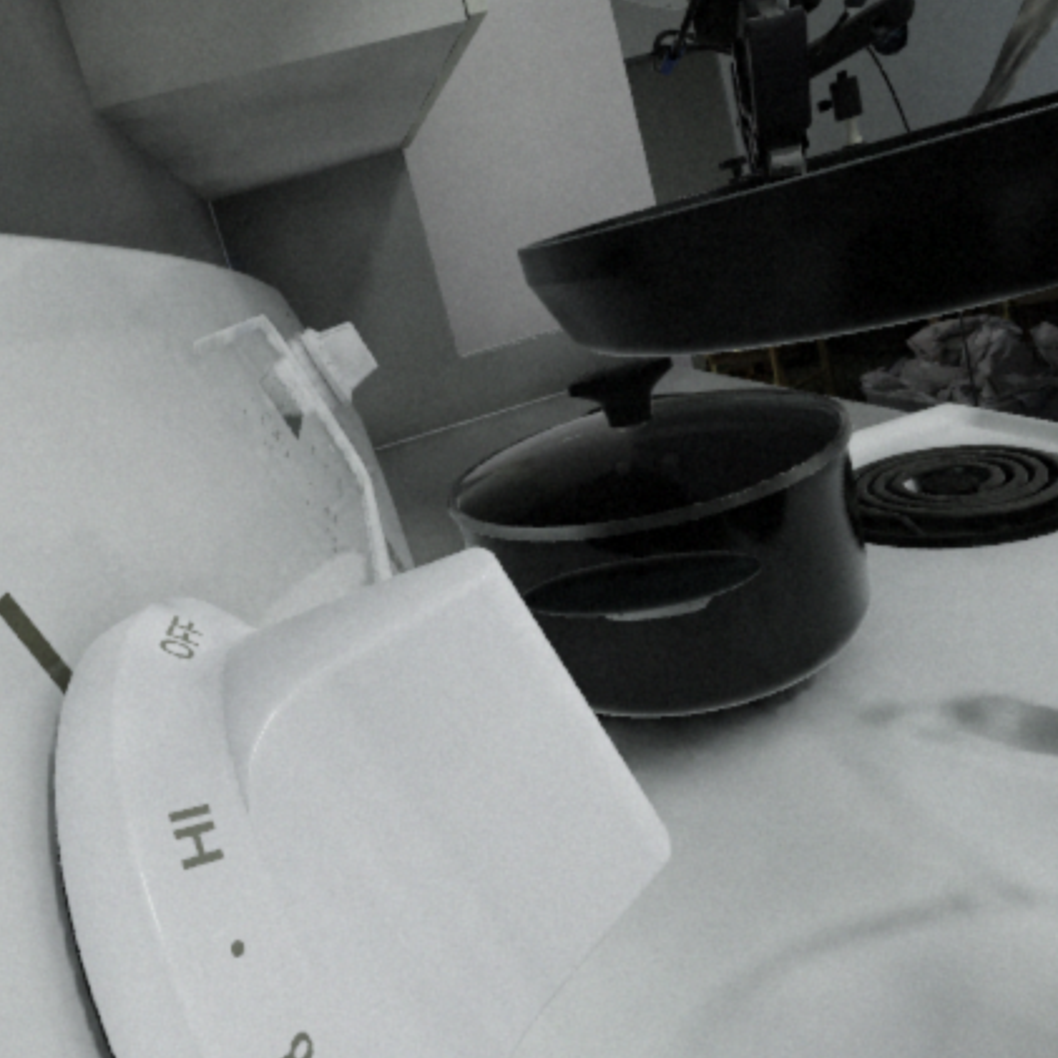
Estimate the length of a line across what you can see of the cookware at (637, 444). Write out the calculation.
Actual size: about 22.9 cm
Opposite edges: (455, 481), (838, 404)
Size in the image = sqrt((838 - 455)^2 + (481 - 404)^2) = 391 px
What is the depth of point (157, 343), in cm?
15.7
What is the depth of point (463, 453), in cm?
111.5
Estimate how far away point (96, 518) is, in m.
0.09
